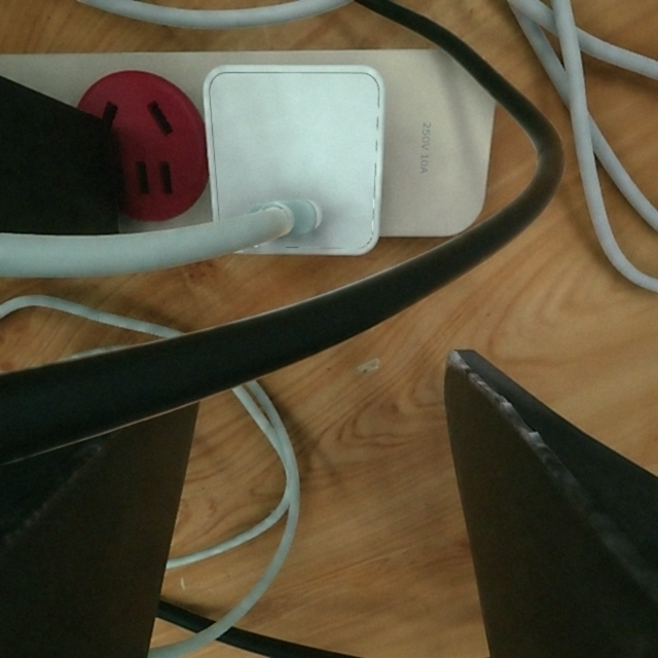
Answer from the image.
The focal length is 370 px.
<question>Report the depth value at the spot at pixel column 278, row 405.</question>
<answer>6.1 inches</answer>
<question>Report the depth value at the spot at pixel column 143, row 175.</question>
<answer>4.1 inches</answer>
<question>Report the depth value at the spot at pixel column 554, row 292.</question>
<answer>5.5 inches</answer>
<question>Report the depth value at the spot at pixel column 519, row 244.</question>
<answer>5.3 inches</answer>
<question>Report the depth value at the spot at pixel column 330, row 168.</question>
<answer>2.7 inches</answer>
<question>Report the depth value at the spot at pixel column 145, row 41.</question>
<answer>4.7 inches</answer>
